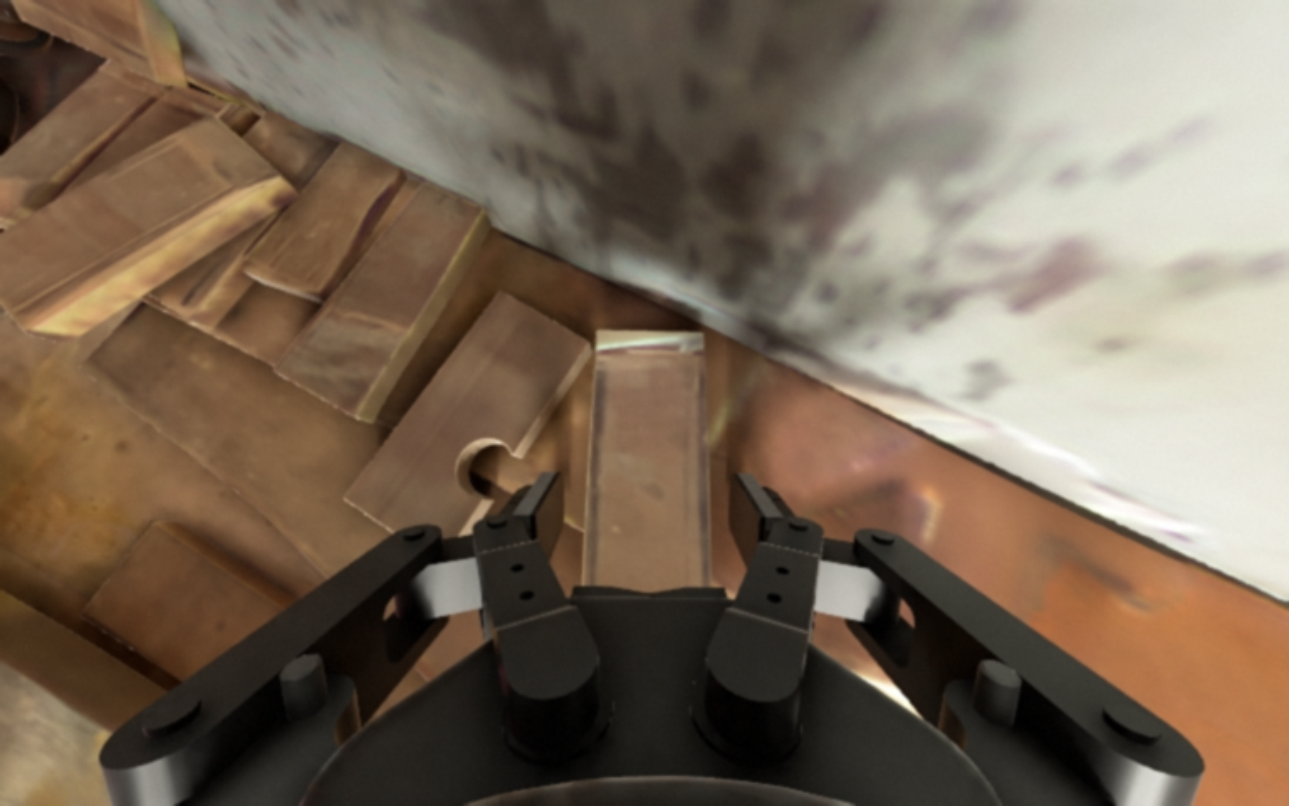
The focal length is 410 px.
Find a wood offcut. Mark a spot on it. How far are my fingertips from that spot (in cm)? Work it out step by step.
Where the fingertips would meet: pixel (646, 500), depth: about 15.1 cm
Wood offcut: pixel (630, 435), depth: about 15.1 cm
Ahead = object depth - fingertip depth = 15.1 - 15.1 = 0.0 cm
Right of the fingertips: about -0.6 cm
Down from the fingertips: about -2.3 cm
Total distance = sqrt(ahead^2 + right^2 + down^2) = sqrt(0.0^2 + (-0.6)^2 + (-2.3)^2) = 2.4 cm
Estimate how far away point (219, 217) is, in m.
0.16
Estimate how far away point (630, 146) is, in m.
0.11
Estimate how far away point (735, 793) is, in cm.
2.4
